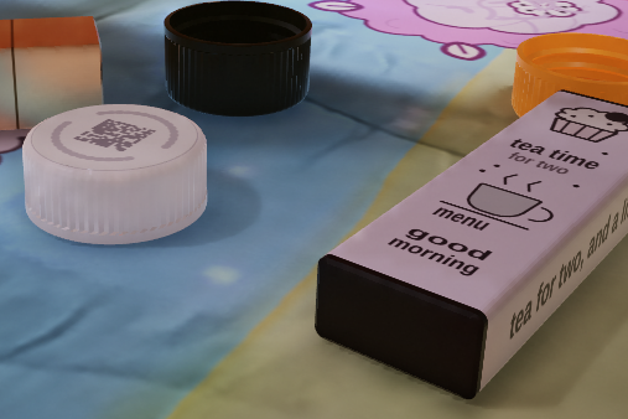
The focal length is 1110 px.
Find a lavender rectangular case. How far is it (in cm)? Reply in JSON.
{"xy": [414, 310], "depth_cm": 13.8}
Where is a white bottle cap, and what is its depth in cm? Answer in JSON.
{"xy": [77, 174], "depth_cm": 16.8}
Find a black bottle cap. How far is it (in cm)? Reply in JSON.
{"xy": [253, 72], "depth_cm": 21.6}
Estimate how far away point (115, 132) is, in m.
0.182
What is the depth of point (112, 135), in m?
0.180
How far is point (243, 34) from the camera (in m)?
0.241
